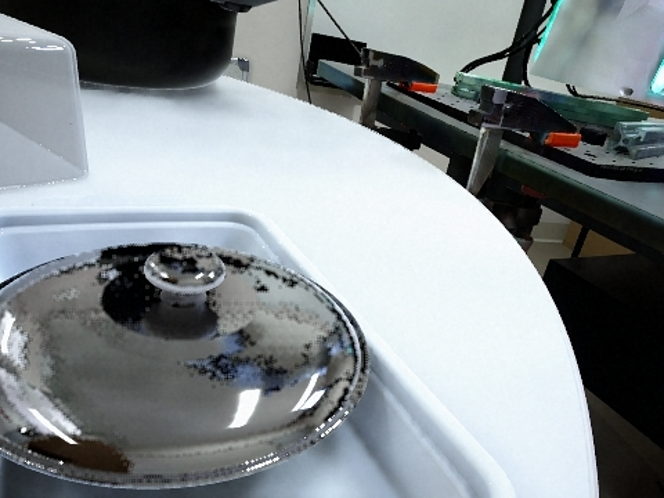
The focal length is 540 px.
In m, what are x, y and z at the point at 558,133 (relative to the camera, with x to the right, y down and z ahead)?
(0.181, -0.092, 0.421)

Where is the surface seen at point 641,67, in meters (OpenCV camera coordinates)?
(0.282, -0.166, 0.477)

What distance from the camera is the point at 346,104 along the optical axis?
1991 millimetres

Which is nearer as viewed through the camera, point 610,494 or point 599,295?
point 599,295

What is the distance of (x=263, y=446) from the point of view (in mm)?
102

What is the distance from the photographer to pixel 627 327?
90.7 centimetres

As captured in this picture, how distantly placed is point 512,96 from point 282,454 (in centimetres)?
35.9

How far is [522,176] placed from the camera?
40.3cm

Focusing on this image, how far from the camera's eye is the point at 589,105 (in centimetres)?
62.8

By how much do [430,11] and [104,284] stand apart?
6.643ft

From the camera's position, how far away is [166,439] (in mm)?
96

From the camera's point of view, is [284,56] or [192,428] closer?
[192,428]

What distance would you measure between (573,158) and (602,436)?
3.770ft

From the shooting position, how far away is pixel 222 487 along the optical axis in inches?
4.57

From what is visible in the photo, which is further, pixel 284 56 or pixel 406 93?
pixel 284 56

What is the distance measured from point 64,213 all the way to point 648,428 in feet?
3.232

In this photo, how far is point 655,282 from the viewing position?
3.387ft

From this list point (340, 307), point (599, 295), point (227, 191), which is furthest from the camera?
point (599, 295)

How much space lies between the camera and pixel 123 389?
0.102 m

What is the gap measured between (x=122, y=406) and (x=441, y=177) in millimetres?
334

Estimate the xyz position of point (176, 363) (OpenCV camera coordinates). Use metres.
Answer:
(-0.031, 0.023, 0.109)

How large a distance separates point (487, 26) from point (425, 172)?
184.4 centimetres

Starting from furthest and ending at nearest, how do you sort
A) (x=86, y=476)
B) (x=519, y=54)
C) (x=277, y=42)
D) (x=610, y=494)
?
(x=277, y=42) → (x=610, y=494) → (x=519, y=54) → (x=86, y=476)
